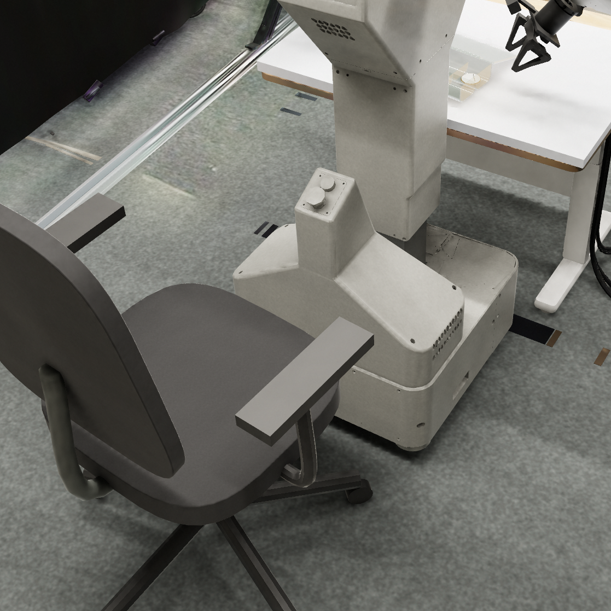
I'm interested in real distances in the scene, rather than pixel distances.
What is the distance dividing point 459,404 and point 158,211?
110.2cm

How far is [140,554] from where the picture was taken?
228.4cm

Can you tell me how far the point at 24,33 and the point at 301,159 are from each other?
3.033 ft

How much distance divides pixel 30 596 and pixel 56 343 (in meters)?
0.900

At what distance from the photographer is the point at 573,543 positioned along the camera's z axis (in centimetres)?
224.6

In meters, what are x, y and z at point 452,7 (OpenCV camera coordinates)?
(0.281, -0.569, 2.065)

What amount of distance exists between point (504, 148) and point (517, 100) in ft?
0.461

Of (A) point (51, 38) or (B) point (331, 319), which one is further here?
(A) point (51, 38)

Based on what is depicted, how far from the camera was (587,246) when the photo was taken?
9.029ft

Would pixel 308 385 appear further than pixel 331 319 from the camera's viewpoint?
No

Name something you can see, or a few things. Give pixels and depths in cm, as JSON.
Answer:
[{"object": "office chair", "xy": [173, 443], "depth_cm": 158.4}]

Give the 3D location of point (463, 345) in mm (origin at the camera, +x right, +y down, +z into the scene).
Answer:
(340, 86, 2334)

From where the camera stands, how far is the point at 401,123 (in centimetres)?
210.9

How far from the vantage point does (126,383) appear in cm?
146.1

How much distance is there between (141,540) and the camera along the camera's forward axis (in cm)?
231.0

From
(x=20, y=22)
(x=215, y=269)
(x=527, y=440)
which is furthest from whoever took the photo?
(x=20, y=22)

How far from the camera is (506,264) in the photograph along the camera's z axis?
2.493m

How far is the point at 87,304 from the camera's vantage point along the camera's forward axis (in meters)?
1.327
